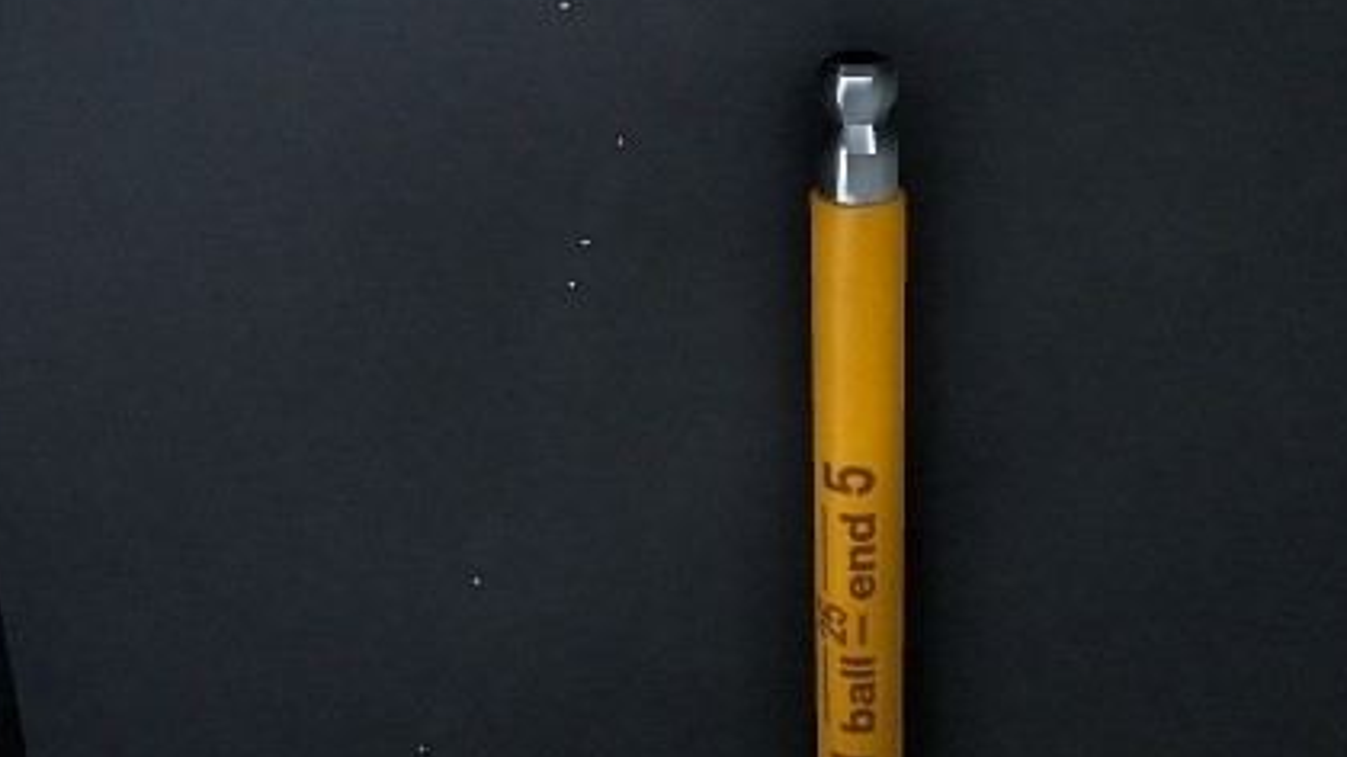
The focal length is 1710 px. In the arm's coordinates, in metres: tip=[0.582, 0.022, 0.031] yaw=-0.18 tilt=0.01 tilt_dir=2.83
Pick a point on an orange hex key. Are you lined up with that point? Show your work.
Orange hex key: pixel (857, 482)
Going straight down, the gripper lands at: (801, 167)
Error right in the image ≈ 0.005 m
Error up in the image ≈ -0.026 m
Image right, in the arm's axes = (cos(yaw), sin(yaw)) = (cos(-0.18), sin(-0.18)) = (0.984, -0.179)
Image up, in the arm's axes = (-sin(yaw), cos(yaw)) = (0.179, 0.984)
Move = error right · image right + error up · image up = 0.005 · (0.984, -0.179) + (-0.026) · (0.179, 0.984) = (0.000, -0.026) m
New position = tip + move = (0.582, 0.022) + (0.000, -0.026) = (0.582, -0.004) m
Length of the move = √(0.000² + (-0.026)²) = 0.026 m
Lined up (within 0.02 m)? 0.026 ≥ 0.02, so no
